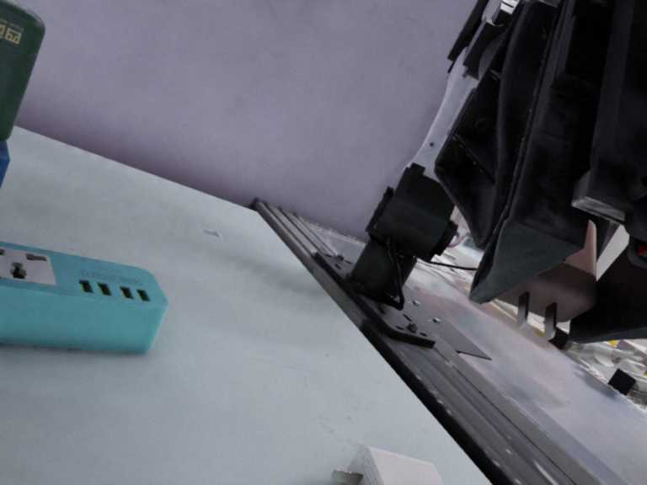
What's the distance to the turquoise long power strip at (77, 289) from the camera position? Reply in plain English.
Estimated at 258 mm.
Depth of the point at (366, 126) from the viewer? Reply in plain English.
Depth: 862 mm.
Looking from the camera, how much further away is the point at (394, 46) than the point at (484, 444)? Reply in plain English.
Roughly 444 mm.
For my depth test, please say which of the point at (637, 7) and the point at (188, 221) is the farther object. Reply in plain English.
The point at (188, 221), by depth.
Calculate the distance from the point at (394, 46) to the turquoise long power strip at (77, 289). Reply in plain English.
Looks like 707 mm.
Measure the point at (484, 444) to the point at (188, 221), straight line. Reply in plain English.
approx 372 mm
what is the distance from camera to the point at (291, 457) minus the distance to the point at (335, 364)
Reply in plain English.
That's about -131 mm.
